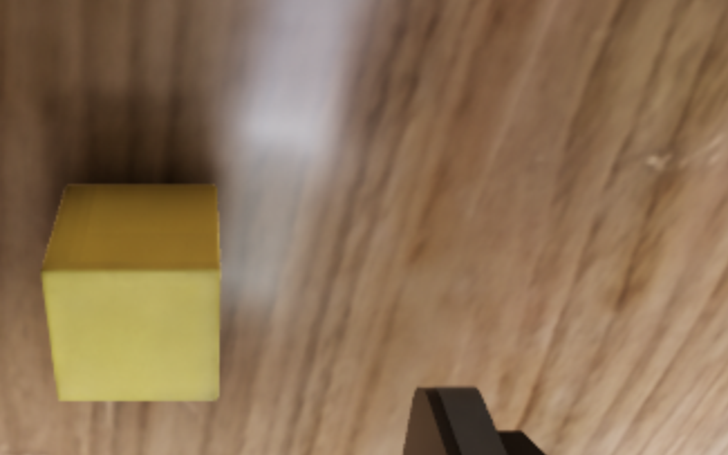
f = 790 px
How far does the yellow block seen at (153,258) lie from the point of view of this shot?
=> 111 mm.
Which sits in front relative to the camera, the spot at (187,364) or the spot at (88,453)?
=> The spot at (187,364).
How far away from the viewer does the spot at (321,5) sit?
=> 121 mm.
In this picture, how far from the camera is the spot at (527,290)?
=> 157 mm.
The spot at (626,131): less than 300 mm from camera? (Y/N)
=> Y.
